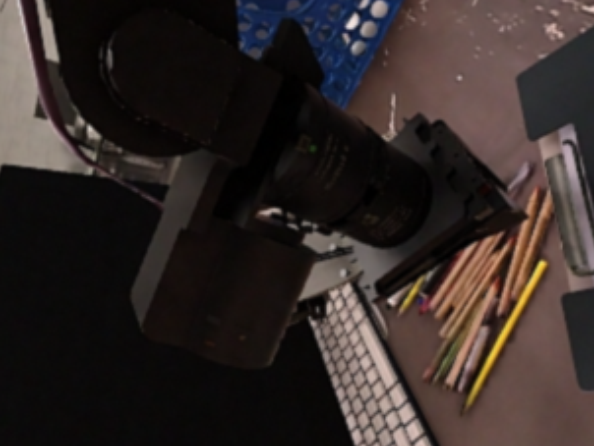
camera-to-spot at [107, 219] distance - 63 centimetres.
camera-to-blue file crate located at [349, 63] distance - 73 centimetres.
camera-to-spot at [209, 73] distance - 15 centimetres.
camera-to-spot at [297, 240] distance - 21 centimetres.
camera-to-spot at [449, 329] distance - 46 centimetres.
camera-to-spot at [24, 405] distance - 41 centimetres.
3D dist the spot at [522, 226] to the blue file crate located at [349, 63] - 43 centimetres.
